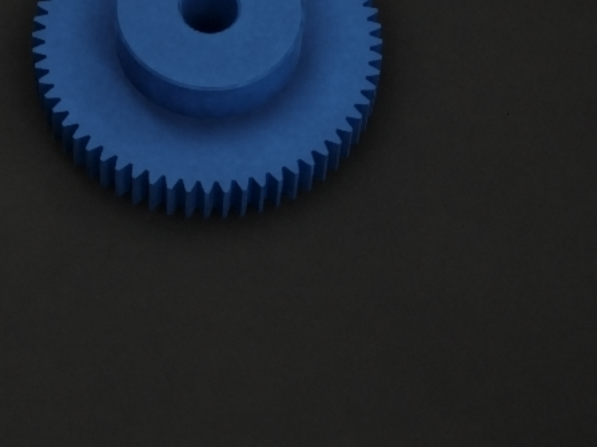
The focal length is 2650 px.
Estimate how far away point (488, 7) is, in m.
0.488
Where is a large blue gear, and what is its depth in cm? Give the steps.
Position in the image: (237, 42)
Edge pixels: (33, 55), (381, 55)
Size in the image = 381 - 33 = 348 px
Actual size: about 6.2 cm
Distance from the camera = focal length * actual size / size in the image = 2650 * 6.2 / 348 = 47.2 cm
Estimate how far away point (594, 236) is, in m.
0.465
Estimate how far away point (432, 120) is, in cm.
47.6
